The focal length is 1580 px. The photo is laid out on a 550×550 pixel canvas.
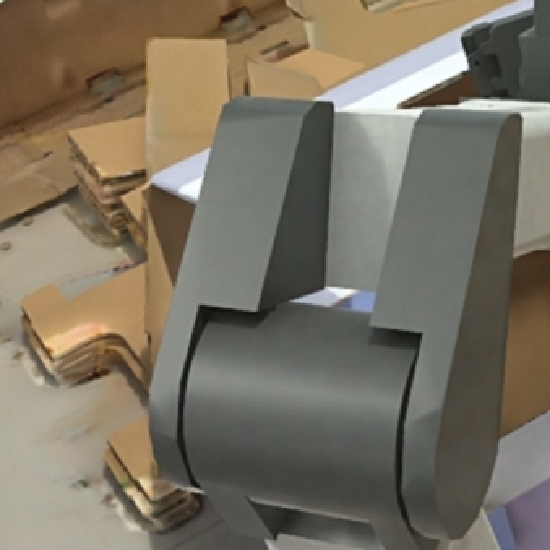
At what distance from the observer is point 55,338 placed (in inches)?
54.51

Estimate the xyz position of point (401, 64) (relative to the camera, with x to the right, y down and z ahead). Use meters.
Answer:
(0.076, -0.127, 0.953)

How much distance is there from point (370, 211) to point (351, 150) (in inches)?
0.80

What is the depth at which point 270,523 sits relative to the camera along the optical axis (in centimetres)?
49.1

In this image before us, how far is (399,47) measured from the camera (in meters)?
1.609

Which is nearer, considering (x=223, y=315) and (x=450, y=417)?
(x=450, y=417)

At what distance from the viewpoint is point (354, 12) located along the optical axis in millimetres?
1652

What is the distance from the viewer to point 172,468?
1.550 feet

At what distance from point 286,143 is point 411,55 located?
50.3 cm

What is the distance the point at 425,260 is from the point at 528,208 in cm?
13.2

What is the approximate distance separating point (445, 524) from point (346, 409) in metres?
0.043

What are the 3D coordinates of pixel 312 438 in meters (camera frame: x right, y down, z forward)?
(0.010, 0.046, 0.445)

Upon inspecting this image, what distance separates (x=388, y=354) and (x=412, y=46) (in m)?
1.196

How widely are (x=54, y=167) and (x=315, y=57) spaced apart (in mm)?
297

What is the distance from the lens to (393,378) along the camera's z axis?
17.28 inches

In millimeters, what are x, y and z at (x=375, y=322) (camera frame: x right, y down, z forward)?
(28, 13, 445)

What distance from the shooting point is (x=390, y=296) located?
446mm

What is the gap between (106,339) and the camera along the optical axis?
1.382 m

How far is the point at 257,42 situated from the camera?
5.836ft

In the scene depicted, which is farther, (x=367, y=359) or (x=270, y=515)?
(x=270, y=515)
